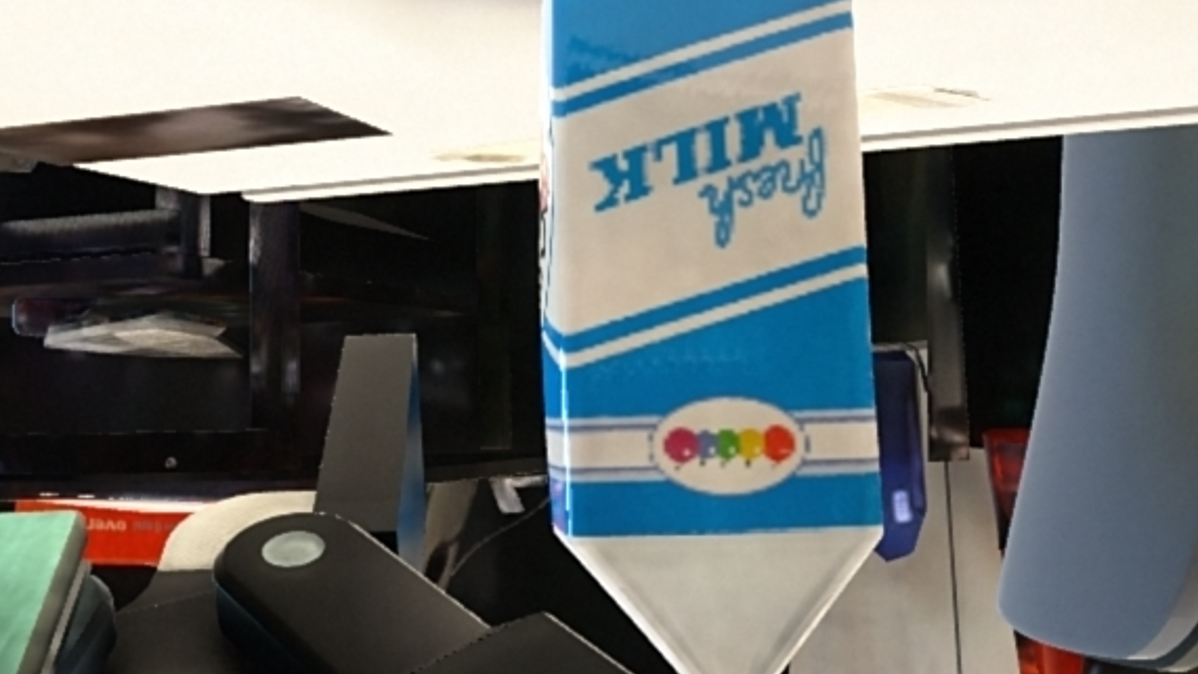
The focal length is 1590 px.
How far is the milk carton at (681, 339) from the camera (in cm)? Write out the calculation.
Real size ~ 4.1 cm
Edges: (541, 348), (870, 329)
Size in the image = sqrt((870 - 541)**2 + (348 - 329)**2) = 330 px
Distance = focal length * real size / size in the image = 1590 * 4.1 / 330 = 19.8 cm
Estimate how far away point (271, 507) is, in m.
0.131
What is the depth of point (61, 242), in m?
1.371
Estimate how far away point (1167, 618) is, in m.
0.762
